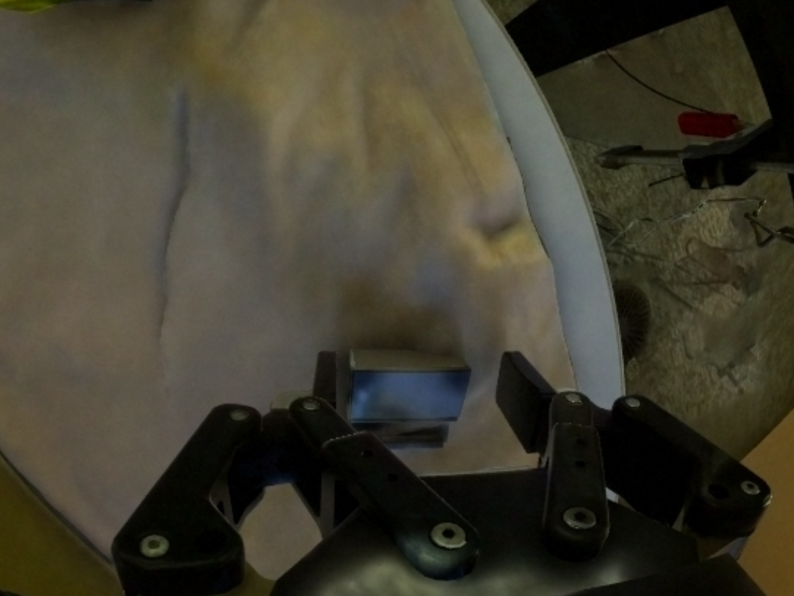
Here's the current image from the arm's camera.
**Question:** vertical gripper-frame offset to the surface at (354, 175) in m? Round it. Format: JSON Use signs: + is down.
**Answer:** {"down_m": -0.07}

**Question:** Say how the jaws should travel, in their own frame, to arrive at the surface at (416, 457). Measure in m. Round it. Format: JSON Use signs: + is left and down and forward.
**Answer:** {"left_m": 0.00, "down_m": 0.05, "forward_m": 0.01}

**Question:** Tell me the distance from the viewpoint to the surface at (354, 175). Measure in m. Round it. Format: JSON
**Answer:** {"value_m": 0.16}

